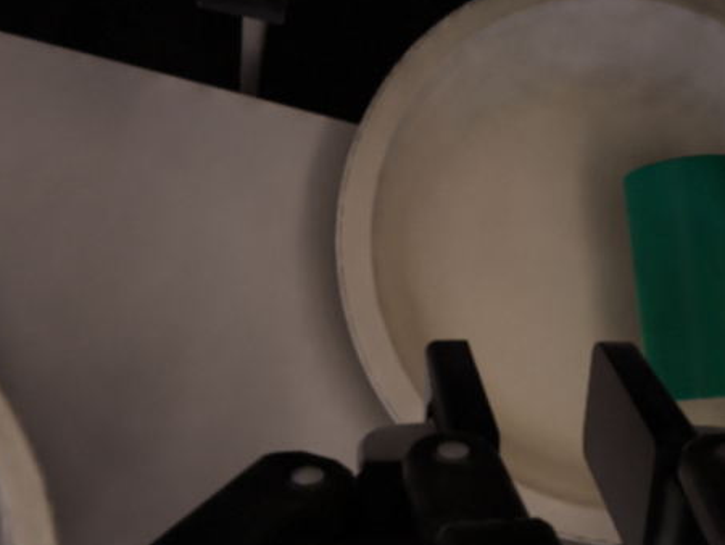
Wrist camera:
distance camera the green block near (x=720, y=291)
(in centimeters) Answer: It's 24.2 centimetres away.
Quick one: depth of the spot at (x=21, y=370) in centimeters? Answer: Looks like 25.0 centimetres.
what is distance between the green block near (x=720, y=291) and the spot at (x=389, y=78)
(in centimeters) Answer: My estimate is 9.7 centimetres.
